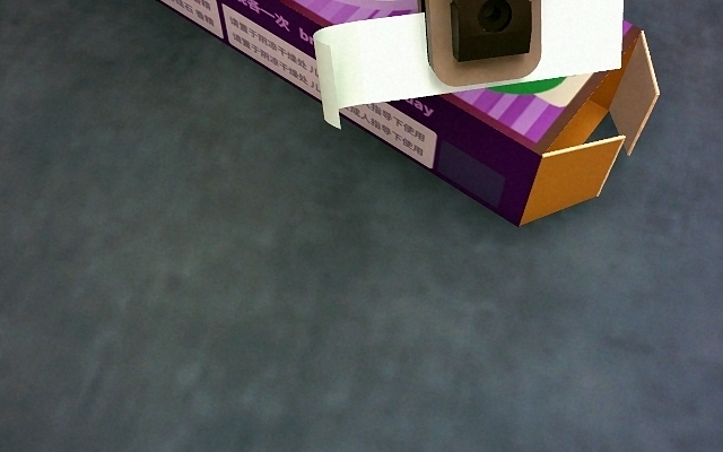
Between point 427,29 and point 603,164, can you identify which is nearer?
point 427,29

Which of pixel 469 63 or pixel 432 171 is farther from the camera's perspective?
pixel 432 171

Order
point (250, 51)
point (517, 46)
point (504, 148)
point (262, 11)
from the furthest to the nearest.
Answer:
point (250, 51), point (262, 11), point (504, 148), point (517, 46)

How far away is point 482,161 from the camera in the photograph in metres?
0.246

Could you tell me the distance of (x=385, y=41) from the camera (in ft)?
0.572

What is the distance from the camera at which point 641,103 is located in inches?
9.96

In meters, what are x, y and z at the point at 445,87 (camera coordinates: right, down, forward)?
(0.018, -0.029, 0.180)

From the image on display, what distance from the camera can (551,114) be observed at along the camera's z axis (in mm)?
233

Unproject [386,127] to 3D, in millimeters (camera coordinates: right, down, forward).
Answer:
(8, -31, 266)

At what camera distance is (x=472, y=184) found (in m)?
0.259

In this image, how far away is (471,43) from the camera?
0.163 m

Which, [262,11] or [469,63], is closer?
[469,63]

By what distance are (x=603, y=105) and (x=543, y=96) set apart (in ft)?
0.174

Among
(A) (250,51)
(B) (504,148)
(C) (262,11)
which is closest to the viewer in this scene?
(B) (504,148)

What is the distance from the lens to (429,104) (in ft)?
0.795

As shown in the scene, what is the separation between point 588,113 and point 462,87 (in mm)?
113

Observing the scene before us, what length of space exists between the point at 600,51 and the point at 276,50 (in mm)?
124

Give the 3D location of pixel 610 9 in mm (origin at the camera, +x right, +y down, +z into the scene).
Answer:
(51, -44, 176)

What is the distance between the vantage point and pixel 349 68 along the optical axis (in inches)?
6.93

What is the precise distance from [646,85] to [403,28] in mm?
105

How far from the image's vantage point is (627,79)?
26.2 cm

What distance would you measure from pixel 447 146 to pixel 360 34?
0.276ft

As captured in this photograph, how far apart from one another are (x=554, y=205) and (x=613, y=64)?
7.8 cm
